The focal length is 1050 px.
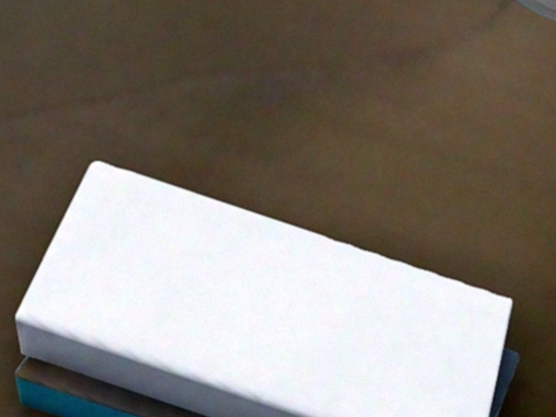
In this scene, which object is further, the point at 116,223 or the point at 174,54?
the point at 174,54

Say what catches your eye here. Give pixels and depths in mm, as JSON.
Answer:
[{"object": "blue block", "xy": [76, 402], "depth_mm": 242}, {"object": "white block", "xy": [377, 382], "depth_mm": 229}]

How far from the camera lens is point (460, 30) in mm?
339

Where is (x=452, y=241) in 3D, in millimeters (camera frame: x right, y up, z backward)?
(49, -9, -295)

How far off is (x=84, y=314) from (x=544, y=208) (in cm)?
14.4

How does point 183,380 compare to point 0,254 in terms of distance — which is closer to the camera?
point 183,380

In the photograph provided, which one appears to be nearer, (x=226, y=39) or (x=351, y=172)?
(x=351, y=172)

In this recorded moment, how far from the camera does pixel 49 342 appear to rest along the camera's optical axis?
0.23 metres

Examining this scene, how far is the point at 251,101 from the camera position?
1.026 feet

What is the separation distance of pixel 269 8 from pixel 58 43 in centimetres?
6.8

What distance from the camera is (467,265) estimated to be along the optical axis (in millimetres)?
291

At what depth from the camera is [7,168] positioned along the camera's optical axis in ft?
0.95

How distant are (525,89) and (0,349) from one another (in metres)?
0.18

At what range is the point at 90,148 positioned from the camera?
0.30 meters

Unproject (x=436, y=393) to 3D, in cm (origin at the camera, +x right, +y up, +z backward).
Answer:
(3.4, -4.0, -22.9)

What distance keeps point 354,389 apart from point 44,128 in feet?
0.41

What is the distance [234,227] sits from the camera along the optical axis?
245 mm

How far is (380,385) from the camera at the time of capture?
0.23 meters
